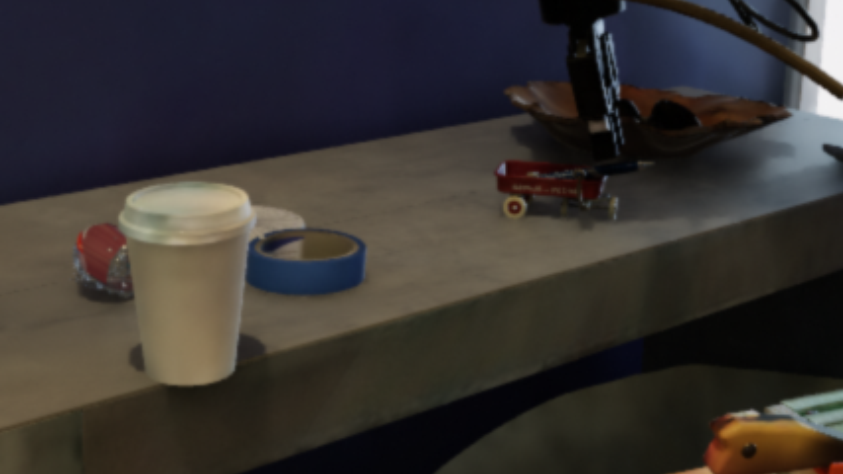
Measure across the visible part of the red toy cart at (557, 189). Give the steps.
Physical size ≈ 9.7 cm
Edges: (498, 189), (604, 189)
Size in pixels = 604 − 498 = 106 px
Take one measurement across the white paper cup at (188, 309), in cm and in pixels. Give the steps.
Physical size ≈ 6.7 cm
Edges: (136, 312), (240, 307)
Size in pixels = √((240 − 136)² + (312 − 307)²) = 104 px
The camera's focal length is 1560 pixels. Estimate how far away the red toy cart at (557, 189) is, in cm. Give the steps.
Distance = focal length × physical size / size in pixels = 1560 × 9.7 / 106 = 142.8 cm
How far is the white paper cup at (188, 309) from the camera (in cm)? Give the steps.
Distance = focal length × physical size / size in pixels = 1560 × 6.7 / 104 = 100.5 cm
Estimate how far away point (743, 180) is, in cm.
159.4
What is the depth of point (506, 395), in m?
1.985
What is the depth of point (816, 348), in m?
1.921
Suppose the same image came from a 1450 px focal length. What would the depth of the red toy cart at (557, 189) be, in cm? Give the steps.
Distance = focal length × physical size / size in pixels = 1450 × 9.7 / 106 = 132.7 cm
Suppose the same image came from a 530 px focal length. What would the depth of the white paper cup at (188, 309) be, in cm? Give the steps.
Distance = focal length × physical size / size in pixels = 530 × 6.7 / 104 = 34.1 cm
